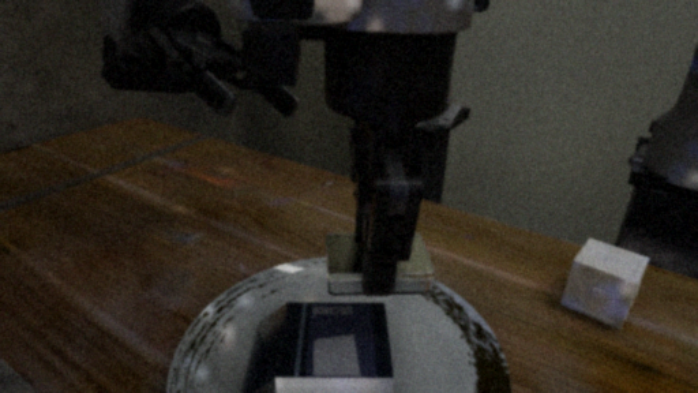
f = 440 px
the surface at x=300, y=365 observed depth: 0.311 m
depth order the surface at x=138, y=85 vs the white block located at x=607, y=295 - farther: the surface at x=138, y=85
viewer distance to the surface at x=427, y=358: 0.366 m
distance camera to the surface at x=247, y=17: 0.215 m
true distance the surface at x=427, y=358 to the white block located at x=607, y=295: 0.177 m
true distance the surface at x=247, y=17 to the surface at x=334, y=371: 0.231 m
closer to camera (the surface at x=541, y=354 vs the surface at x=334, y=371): the surface at x=334, y=371
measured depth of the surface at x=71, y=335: 0.386 m
